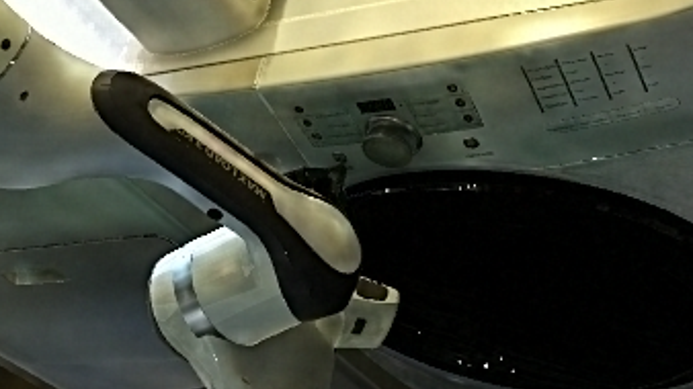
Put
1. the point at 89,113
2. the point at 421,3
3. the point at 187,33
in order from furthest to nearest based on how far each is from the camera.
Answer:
the point at 187,33 > the point at 421,3 > the point at 89,113

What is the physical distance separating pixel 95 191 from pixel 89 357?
0.657 metres

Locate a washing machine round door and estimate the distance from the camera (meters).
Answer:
(568,258), 1.152 meters

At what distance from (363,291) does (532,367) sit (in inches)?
20.56

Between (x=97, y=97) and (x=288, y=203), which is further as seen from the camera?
(x=288, y=203)

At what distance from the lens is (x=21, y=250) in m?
1.659

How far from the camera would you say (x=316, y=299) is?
0.824 m

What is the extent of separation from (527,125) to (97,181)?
62.5 centimetres

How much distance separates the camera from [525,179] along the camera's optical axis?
109.0 centimetres

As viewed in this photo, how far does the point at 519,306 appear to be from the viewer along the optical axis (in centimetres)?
127.1

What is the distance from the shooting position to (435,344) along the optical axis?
144.5 cm

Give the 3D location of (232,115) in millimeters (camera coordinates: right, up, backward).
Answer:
(-119, 83, -1165)

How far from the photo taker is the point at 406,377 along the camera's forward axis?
1.696m

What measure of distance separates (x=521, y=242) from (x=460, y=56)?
0.247 metres

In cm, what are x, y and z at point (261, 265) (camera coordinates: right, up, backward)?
(-6.3, -5.2, -82.2)

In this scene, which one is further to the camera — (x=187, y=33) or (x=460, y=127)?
(x=187, y=33)

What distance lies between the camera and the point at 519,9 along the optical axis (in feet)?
3.232

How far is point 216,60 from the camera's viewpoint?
1172 millimetres
